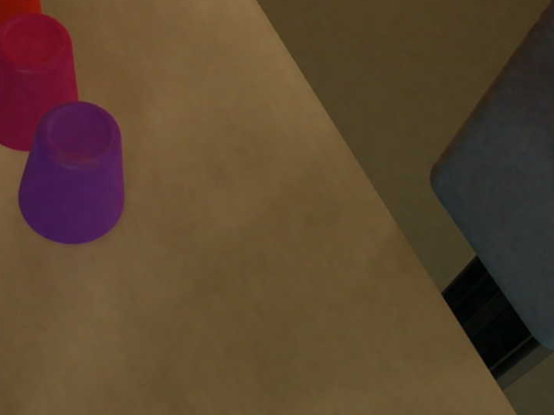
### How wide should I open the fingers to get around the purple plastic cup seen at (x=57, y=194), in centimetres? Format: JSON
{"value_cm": 6.9}

